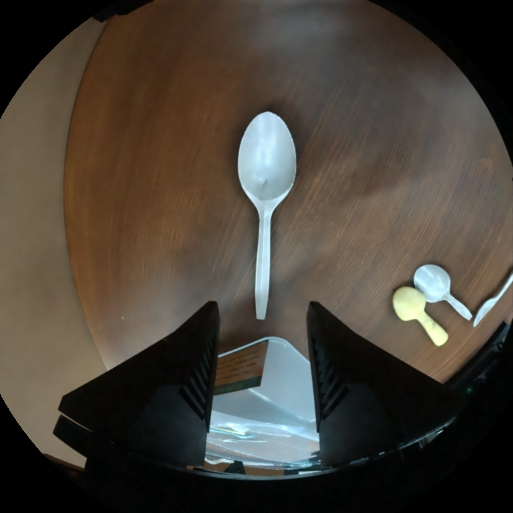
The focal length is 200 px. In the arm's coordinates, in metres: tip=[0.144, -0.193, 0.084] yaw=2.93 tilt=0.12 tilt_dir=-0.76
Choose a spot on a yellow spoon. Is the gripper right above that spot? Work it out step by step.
Yellow spoon: at (405, 298)
Spot straight below the gripper: (271, 255)
Offset right in the image ≈ 0.128 m
Offset up in the image ≈ -0.033 m
Image right, in the arm's axes = (cos(yaw), sin(yaw)) = (cos(2.93), sin(2.93)) = (-0.978, 0.210)
Image up, in the arm's axes = (-sin(yaw), cos(yaw)) = (-0.210, -0.978)
Move = offset right * image right + offset up * image up = 0.128 * (-0.978, 0.210) + (-0.033) * (-0.210, -0.978) = (-0.118, 0.059) m
Goal = tip + move = (0.144, -0.193) + (-0.118, 0.059) = (0.026, -0.134) m
Length of the move = sqrt((-0.118)^2 + 0.059^2) = 0.132 m
Lined up (within 0.02 m)? 0.132 >= 0.02, so no
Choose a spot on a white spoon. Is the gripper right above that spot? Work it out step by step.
White spoon: at (270, 140)
Spot straight below the gripper: (271, 255)
Offset right in the image ≈ -0.001 m
Offset up in the image ≈ 0.085 m
Image right, in the arm's axes = (cos(yaw), sin(yaw)) = (cos(2.93), sin(2.93)) = (-0.978, 0.210)
Image up, in the arm's axes = (-sin(yaw), cos(yaw)) = (-0.210, -0.978)
Move = offset right * image right + offset up * image up = -0.001 * (-0.978, 0.210) + 0.085 * (-0.210, -0.978) = (-0.017, -0.083) m
Goal = tip + move = (0.144, -0.193) + (-0.017, -0.083) = (0.127, -0.276) m
Length of the move = sqrt((-0.017)^2 + (-0.083)^2) = 0.085 m
Lined up (within 0.02 m)? 0.085 >= 0.02, so no
